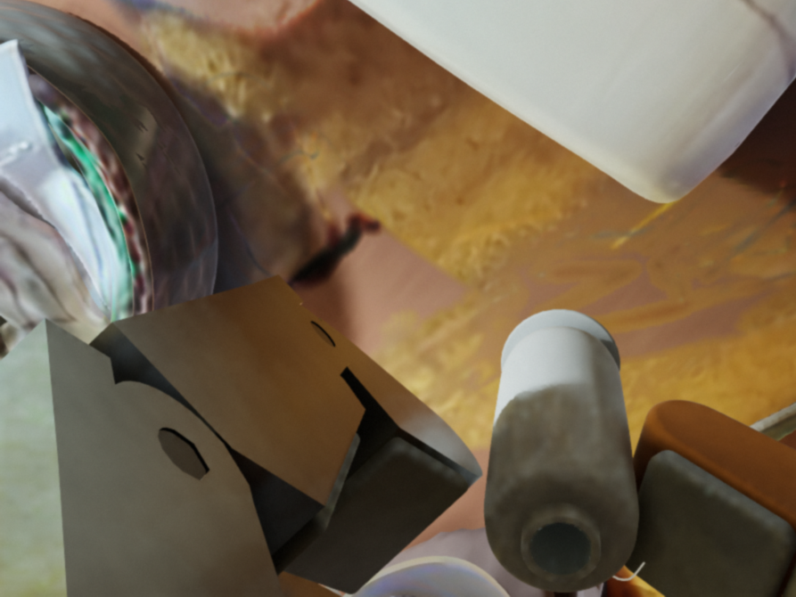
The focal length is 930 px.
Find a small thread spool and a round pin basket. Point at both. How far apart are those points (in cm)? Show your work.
Small thread spool: pixel (547, 363), depth ≈ 17.1 cm
Round pin basket: pixel (109, 90), depth ≈ 22.8 cm
Difference in the image plane ≈ 11.8 cm
Depth difference = 22.8 - 17.1 = 5.7 cm
Straight-line distance = sqrt(difference in the image plane^2 + depth difference^2) = sqrt(11.8^2 + 5.7^2) = 13.1 cm
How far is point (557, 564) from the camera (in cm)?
14.0
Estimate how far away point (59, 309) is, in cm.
23.2
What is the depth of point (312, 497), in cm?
8.3
